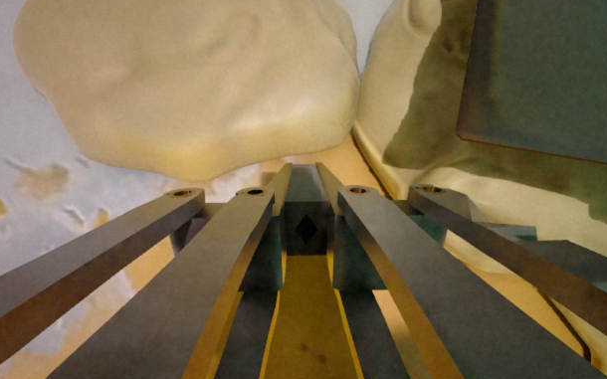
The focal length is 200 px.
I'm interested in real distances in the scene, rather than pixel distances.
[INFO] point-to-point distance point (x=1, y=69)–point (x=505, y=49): 0.318m
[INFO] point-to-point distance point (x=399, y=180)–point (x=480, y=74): 0.055m
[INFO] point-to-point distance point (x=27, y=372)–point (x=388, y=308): 0.210m
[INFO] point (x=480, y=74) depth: 0.070m
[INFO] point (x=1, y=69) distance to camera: 0.149m
